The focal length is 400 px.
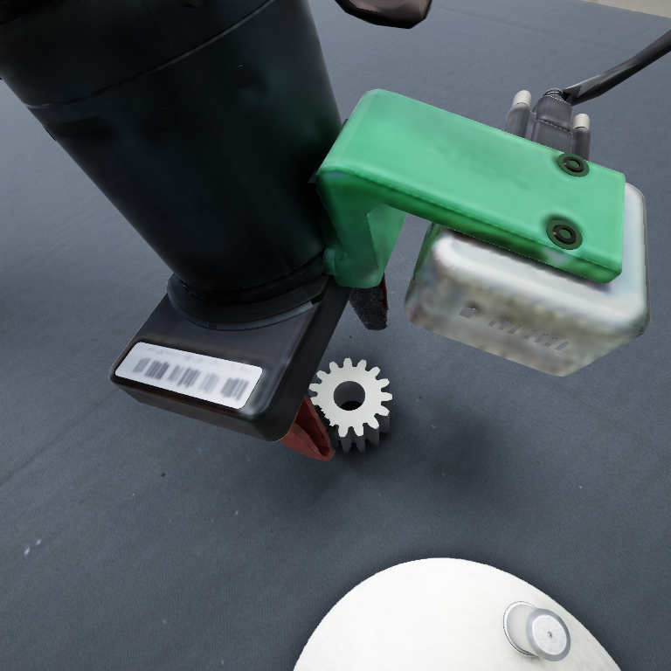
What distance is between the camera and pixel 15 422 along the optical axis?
0.232m

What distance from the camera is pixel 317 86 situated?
0.076 m

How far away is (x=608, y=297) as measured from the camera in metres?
0.072

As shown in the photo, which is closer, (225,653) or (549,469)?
(225,653)

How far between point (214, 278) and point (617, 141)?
363mm

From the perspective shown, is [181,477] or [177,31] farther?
[181,477]

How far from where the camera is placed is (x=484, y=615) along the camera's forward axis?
0.158m

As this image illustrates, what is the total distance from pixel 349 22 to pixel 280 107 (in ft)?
1.725

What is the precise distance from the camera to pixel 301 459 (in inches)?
8.07

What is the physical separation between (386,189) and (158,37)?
0.040 metres

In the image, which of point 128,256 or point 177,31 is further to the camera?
point 128,256

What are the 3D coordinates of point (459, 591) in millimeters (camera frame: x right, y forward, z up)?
(51, 163, -105)

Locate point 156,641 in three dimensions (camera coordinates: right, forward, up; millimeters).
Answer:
(-76, 170, -131)

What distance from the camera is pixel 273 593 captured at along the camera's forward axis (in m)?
0.175

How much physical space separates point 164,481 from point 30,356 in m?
0.135

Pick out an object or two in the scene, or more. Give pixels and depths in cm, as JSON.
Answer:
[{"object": "silver planetary gear", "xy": [359, 427], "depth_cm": 18.5}]

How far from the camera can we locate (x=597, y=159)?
1.001ft

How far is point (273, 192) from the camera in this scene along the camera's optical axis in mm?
77
